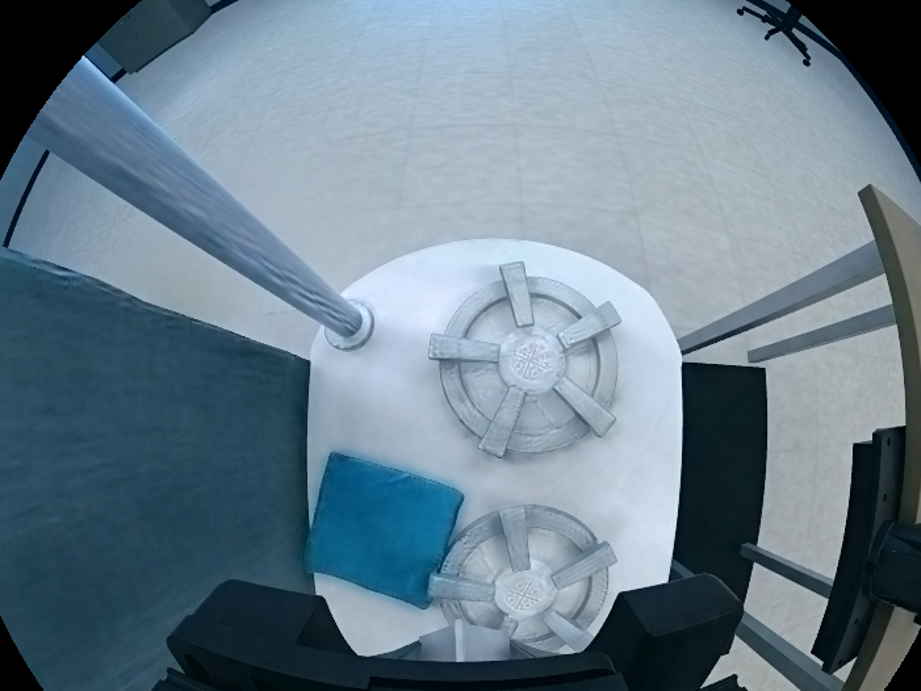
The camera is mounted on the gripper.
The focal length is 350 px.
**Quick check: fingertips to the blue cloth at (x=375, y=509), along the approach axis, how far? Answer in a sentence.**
The gripper's remaining advance to be level with the blue cloth is 0.119m.

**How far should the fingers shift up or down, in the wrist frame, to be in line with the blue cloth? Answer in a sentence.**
The TCP, moving up or down in the tool frame to center on the blue cloth, needs to go 0.008m up.

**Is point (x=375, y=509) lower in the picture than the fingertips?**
No.

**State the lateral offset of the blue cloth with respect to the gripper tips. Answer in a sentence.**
In the left-right direction, the blue cloth is displaced from the claw by 0.063m to the left.

